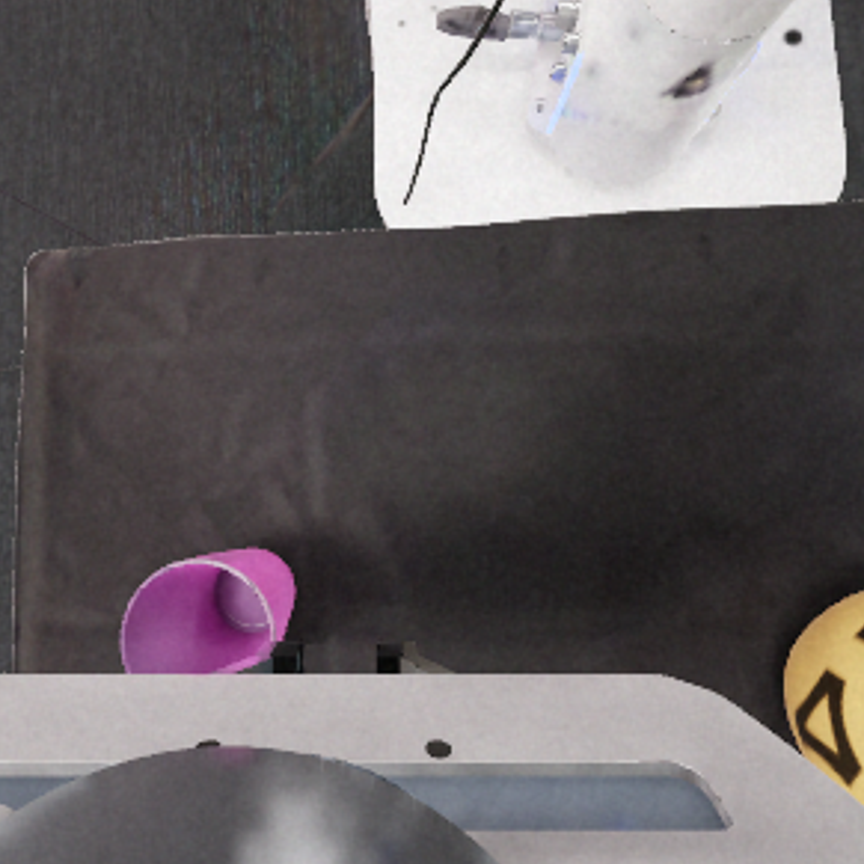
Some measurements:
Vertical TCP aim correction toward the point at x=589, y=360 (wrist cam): up
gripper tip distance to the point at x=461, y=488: 15 centimetres
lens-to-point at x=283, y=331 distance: 31 centimetres
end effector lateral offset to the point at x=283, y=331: left 5 centimetres
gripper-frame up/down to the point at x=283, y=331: up 17 centimetres
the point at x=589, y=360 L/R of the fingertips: right
